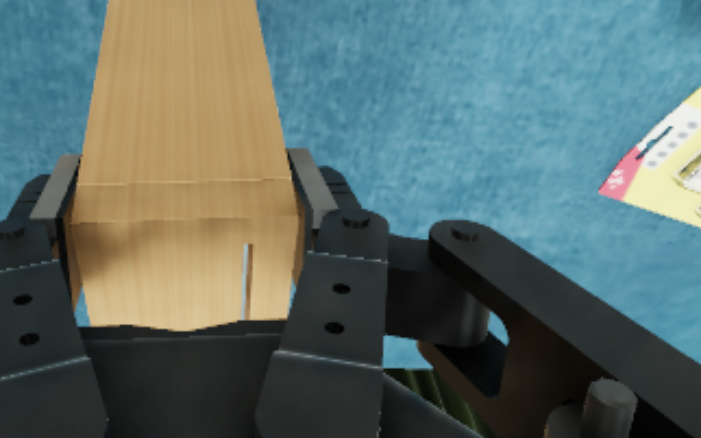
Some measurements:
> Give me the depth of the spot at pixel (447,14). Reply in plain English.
Roughly 395mm from the viewpoint.
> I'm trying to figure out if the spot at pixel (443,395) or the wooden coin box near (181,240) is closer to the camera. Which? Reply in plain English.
The closer one is the wooden coin box near (181,240).
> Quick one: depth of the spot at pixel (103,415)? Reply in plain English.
63mm or so.
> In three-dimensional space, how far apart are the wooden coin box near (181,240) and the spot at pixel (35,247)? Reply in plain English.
Somewhere around 33mm.
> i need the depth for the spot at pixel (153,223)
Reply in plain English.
Around 124mm.
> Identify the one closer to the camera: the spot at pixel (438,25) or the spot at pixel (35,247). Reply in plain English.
That would be the spot at pixel (35,247).
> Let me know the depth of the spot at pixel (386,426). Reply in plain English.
79mm.
